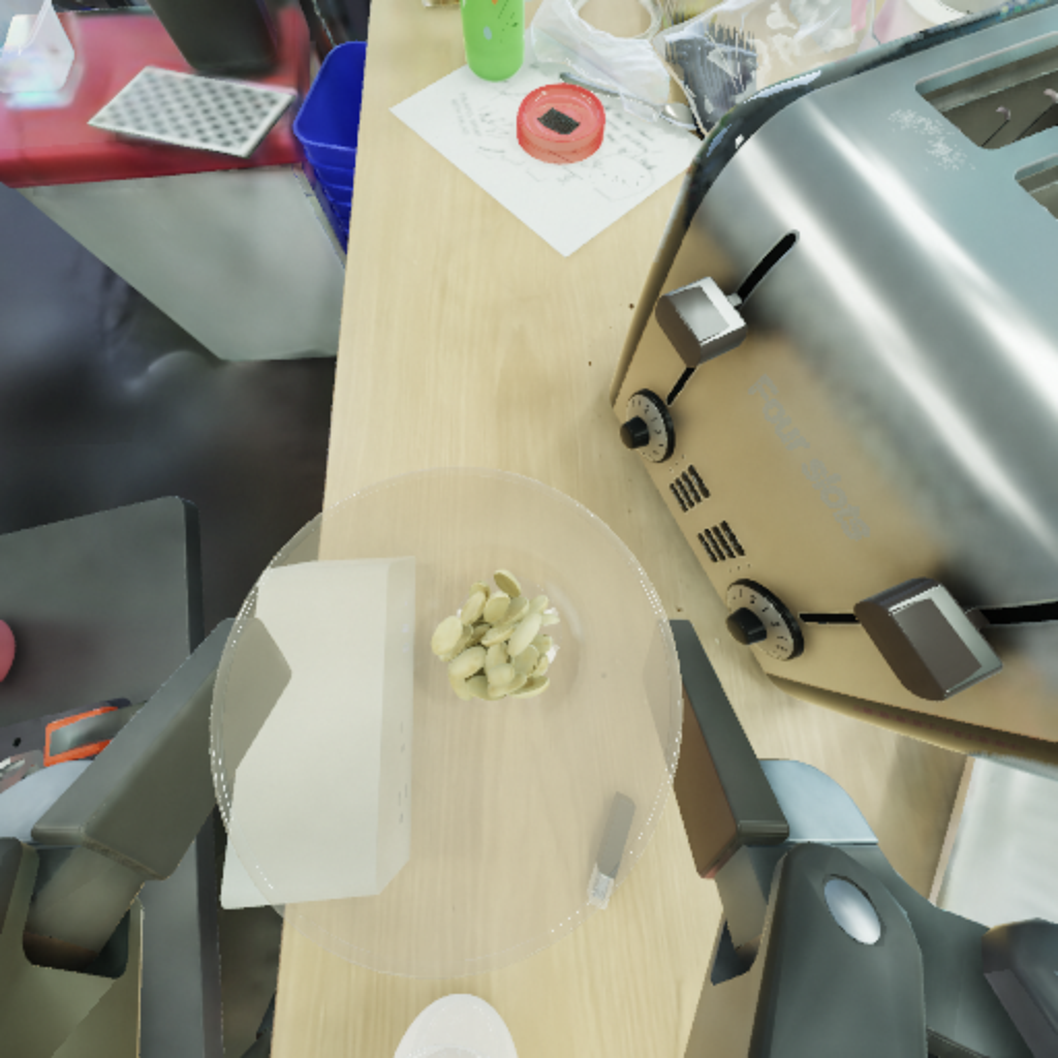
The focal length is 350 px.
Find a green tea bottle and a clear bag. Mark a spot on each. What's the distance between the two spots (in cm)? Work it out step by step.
Green tea bottle: pixel (494, 50), depth ≈ 37.3 cm
Clear bag: pixel (552, 23), depth ≈ 40.3 cm
Offset across the image ≈ 9.5 cm
Depth offset = 40.3 − 37.3 = 3.0 cm
Distance = √(offset across the image² + depth offset²) = √(9.5² + 3.0²) = 10.0 cm
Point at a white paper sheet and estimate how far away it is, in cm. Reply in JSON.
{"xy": [645, 153], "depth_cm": 37.3}
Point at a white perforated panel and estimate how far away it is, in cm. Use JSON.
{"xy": [218, 106], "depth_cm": 61.7}
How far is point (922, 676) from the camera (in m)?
0.110
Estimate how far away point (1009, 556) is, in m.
0.104
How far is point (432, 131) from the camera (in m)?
0.381
